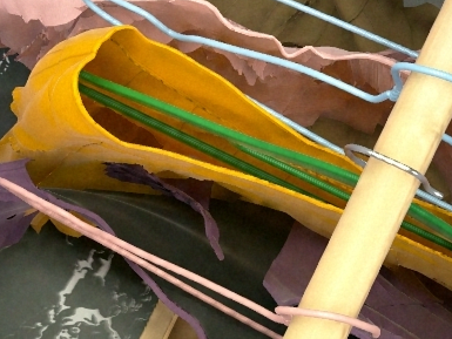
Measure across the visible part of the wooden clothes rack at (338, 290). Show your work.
Real size ≈ 7.8 cm
Opposite edges: (327, 311), (395, 167)
Size in the image = √((395 − 327)² + (311 − 167)²) = 159 px
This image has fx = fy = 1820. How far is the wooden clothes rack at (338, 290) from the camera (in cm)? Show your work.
Depth = focal length × real size ÷ size in the image = 1820 × 7.8 ÷ 159 = 89.3 cm
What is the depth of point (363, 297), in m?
0.880
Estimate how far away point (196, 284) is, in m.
1.117
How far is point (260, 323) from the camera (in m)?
1.103
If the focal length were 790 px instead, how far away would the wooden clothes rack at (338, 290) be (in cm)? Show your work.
Depth = focal length × real size ÷ size in the image = 790 × 7.8 ÷ 159 = 38.8 cm
